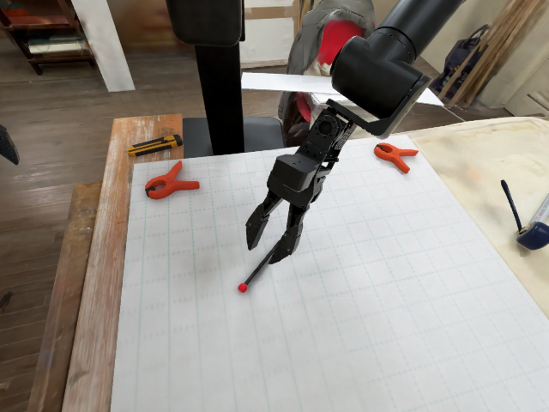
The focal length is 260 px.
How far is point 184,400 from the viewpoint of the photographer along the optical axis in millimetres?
408

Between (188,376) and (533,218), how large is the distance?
2.811 ft

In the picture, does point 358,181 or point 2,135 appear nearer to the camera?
point 2,135

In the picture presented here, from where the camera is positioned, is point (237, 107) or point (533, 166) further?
point (237, 107)

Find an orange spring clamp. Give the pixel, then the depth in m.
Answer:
(166, 180), 0.625 m

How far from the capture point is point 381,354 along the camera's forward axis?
46.3 cm

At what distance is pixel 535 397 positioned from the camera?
17.24 inches

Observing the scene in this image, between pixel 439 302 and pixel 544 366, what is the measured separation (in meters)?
0.18

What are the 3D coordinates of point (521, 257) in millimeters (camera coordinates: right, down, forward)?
(561, 116, 596)

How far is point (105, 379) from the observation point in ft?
1.38

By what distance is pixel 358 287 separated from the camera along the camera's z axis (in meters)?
0.53

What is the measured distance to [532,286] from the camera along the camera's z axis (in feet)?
1.83

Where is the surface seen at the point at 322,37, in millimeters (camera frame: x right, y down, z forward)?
(246, -856, 1335)

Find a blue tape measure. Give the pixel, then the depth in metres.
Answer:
[528,236], 0.574 metres

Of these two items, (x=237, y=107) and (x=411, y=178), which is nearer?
(x=411, y=178)

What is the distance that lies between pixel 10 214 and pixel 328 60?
6.190 feet

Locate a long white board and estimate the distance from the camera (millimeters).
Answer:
[314,84], 1294 millimeters

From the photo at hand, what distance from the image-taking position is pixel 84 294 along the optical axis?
1.610ft

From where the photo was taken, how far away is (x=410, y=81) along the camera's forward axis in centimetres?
33.9

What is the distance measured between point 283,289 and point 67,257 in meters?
0.45
